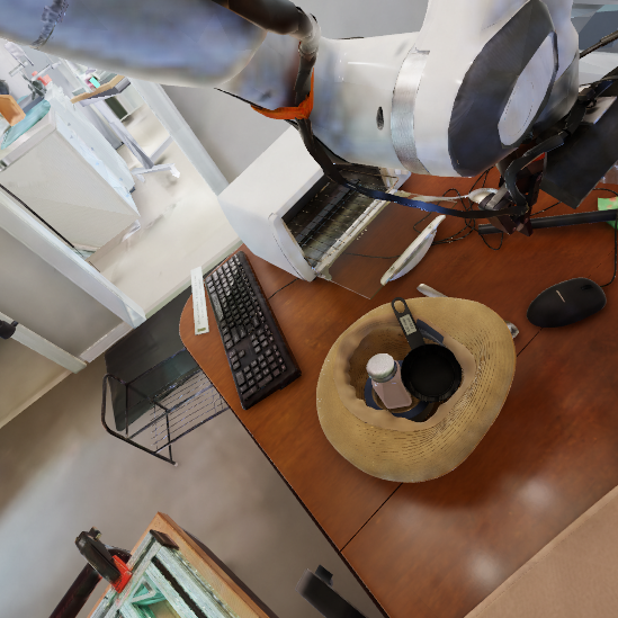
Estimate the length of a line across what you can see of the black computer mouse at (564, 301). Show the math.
Physical size ≈ 6.5 cm
Opposite edges: (557, 283), (572, 322)
Apparent size = √((572 − 557)² + (322 − 283)²) = 42 px
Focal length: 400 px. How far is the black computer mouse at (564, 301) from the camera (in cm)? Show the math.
Distance = focal length × physical size ÷ apparent size = 400 × 6.5 ÷ 42 = 61.9 cm
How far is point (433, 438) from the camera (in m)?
0.498
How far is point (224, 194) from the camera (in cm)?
89.8
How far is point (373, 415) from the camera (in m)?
0.576
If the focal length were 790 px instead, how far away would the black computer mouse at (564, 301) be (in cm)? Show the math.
Distance = focal length × physical size ÷ apparent size = 790 × 6.5 ÷ 42 = 122.3 cm
